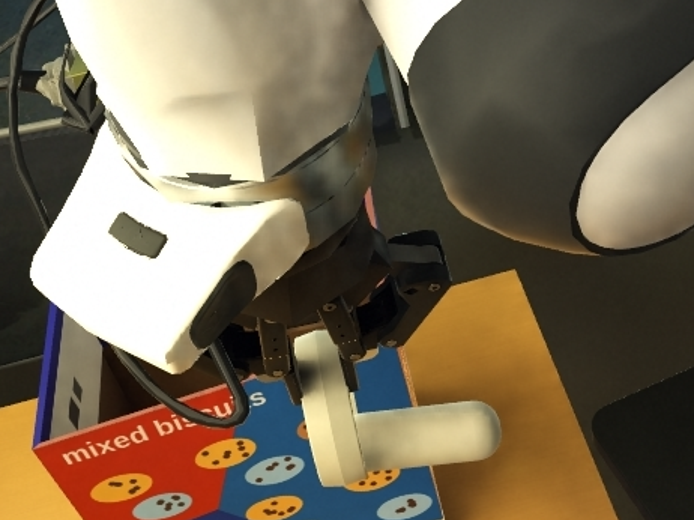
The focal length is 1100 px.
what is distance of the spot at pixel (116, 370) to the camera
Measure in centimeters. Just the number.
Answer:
87.8
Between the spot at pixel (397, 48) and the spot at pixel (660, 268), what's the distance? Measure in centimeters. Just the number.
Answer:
212.0
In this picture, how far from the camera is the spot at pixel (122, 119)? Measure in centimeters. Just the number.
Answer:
33.7
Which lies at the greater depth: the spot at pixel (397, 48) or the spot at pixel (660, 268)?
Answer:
spot at pixel (660, 268)
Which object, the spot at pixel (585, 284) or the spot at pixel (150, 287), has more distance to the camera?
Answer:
spot at pixel (585, 284)
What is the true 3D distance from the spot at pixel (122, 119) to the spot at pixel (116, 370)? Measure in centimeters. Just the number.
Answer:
56.8
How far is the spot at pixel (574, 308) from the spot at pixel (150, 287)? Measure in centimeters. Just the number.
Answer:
200.6
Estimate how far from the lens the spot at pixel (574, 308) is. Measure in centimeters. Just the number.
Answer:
228.3
